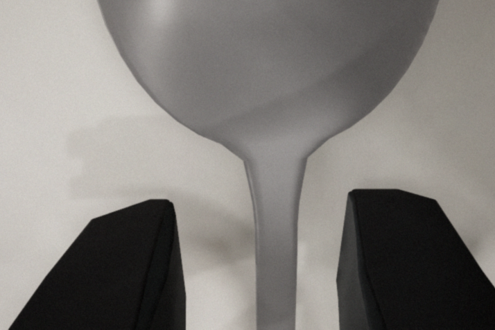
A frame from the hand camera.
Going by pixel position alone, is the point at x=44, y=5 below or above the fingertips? above
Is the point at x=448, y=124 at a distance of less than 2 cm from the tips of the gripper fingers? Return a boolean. false
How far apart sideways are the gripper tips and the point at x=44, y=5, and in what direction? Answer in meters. left 0.027 m
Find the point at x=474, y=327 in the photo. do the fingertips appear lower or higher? higher
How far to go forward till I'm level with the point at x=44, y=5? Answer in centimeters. 0.5 cm
